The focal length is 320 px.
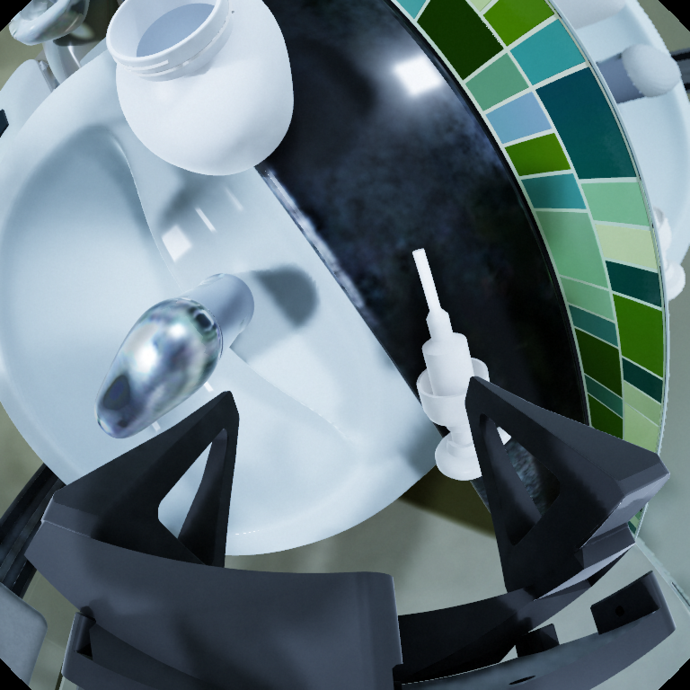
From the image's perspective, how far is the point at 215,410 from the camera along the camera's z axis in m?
0.097

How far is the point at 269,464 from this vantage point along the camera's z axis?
0.392m

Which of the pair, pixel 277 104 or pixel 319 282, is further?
pixel 319 282

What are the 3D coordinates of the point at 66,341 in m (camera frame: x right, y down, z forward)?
(-0.372, -0.004, 0.317)

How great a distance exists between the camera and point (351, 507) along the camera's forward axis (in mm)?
338

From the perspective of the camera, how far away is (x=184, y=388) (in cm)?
14.6

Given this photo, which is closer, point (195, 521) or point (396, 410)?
point (195, 521)

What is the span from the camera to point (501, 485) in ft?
0.300

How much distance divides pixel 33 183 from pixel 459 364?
40.8cm

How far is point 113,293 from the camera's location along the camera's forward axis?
13.75 inches

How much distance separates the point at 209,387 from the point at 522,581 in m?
0.431

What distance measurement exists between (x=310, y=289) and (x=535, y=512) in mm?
210

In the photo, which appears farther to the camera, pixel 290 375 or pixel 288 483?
pixel 288 483

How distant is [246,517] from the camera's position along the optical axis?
0.360 m

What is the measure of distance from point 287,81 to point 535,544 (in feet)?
0.553

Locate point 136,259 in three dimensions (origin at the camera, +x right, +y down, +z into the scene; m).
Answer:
(-0.267, -0.110, 0.340)

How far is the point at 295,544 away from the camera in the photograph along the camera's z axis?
1.180 feet

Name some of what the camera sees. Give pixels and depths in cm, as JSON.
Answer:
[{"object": "chrome tap", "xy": [216, 295], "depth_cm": 18.3}, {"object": "white pump", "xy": [452, 355], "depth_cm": 15.7}, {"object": "white soap bottle", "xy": [206, 76], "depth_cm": 6.3}]
